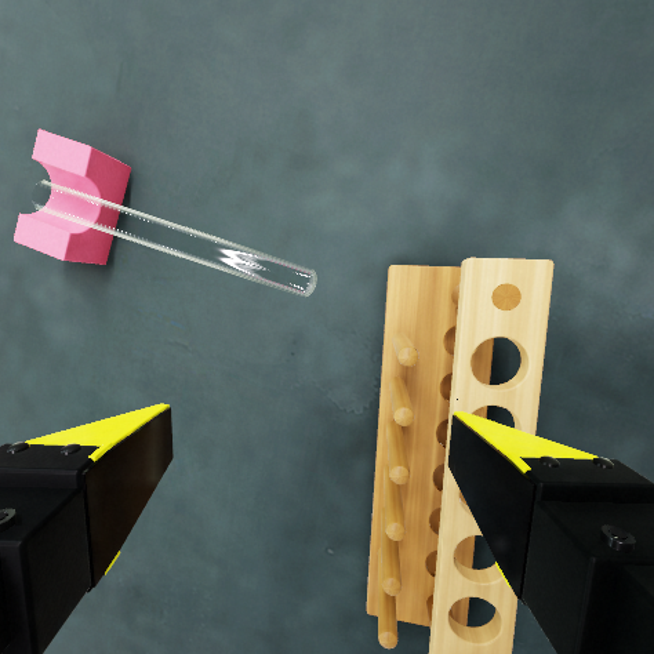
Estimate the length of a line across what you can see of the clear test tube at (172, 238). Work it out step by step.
True span ≈ 19.9 cm
Edge pixels: (31, 192), (315, 285)
Span in the image = sqrt((315 - 31)^2 + (285 - 192)^2) = 299 px
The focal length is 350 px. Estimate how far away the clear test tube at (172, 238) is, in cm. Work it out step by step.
Depth = focal length * true span / span in the image = 350 * 19.9 / 299 = 23.3 cm
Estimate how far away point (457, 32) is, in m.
0.219
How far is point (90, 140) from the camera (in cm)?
26.9
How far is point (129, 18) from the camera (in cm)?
25.6
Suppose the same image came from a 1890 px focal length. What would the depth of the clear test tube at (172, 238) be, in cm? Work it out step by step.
Depth = focal length * true span / span in the image = 1890 * 19.9 / 299 = 125.8 cm
